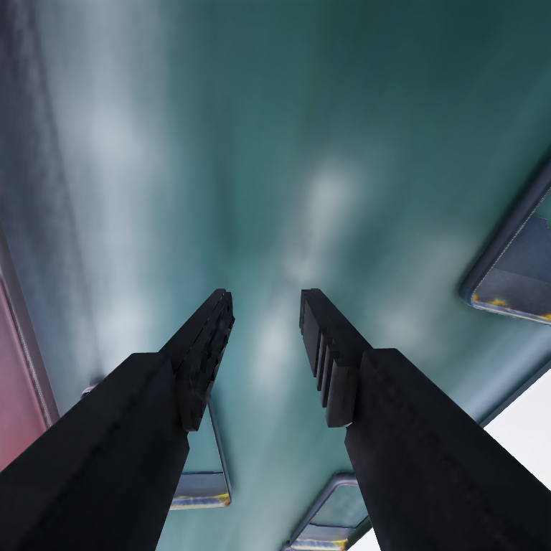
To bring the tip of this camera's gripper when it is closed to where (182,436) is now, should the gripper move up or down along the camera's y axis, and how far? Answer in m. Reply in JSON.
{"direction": "down", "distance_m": 0.017}

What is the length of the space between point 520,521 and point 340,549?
1.300 ft

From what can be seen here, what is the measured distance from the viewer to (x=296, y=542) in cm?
21.6

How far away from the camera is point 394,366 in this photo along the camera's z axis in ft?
0.08

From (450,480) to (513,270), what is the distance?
0.433ft

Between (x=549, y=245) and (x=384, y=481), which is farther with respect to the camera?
(x=549, y=245)

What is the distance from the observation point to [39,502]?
13 mm

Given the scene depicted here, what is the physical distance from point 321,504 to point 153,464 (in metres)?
0.26

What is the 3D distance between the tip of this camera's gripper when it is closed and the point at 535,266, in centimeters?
13.9

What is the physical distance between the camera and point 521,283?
91 millimetres

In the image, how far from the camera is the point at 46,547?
0.01m

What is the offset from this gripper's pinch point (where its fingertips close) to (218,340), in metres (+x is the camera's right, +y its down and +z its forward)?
(-0.013, 0.005, -0.020)

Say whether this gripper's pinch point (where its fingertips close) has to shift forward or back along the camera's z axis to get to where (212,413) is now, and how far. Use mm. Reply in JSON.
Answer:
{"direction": "forward", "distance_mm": 49}

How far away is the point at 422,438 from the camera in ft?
0.06

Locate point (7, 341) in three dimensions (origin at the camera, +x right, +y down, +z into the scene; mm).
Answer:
(-138, 34, 89)

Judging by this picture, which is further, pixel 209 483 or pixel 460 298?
pixel 209 483

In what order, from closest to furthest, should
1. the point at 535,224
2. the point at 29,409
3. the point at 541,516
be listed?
the point at 541,516
the point at 535,224
the point at 29,409

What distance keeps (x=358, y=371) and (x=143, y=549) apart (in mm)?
37

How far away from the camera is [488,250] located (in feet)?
0.27

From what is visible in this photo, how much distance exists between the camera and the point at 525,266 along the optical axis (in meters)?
0.09

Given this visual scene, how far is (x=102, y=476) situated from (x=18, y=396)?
0.539 feet

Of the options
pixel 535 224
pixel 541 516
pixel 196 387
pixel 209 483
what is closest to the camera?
pixel 541 516

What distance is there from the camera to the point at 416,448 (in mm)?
19

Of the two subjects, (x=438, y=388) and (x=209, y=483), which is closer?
(x=438, y=388)

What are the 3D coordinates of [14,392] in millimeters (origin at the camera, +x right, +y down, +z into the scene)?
(-148, 67, 98)

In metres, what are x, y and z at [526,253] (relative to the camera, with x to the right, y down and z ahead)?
(0.125, -0.011, 0.086)

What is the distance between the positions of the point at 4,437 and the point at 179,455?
165 mm
